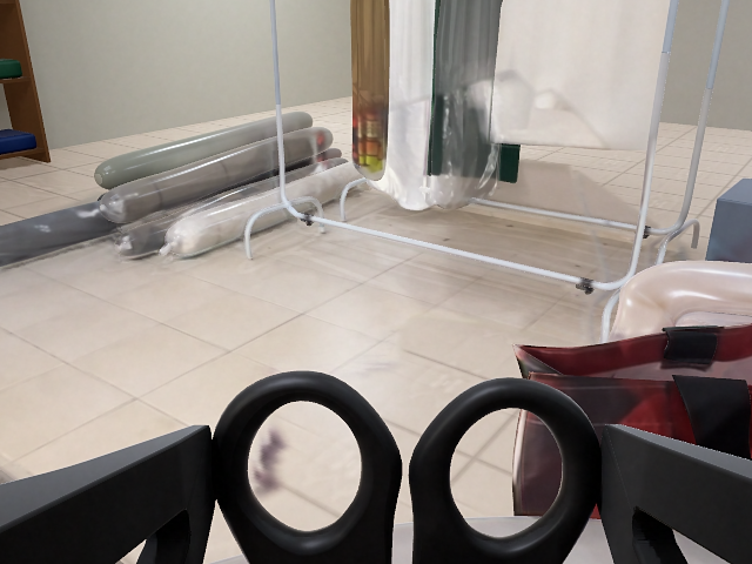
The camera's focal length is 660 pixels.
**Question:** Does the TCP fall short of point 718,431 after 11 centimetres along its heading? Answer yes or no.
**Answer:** Yes

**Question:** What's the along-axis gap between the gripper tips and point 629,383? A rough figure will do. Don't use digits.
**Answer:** Twenty-eight centimetres

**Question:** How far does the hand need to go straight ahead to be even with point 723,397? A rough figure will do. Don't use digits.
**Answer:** Twenty-six centimetres

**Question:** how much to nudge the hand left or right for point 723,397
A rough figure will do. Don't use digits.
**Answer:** Right twenty centimetres

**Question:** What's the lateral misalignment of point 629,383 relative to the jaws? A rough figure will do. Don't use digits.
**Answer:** Right fifteen centimetres

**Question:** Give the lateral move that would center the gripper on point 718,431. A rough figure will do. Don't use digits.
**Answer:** Right twenty centimetres

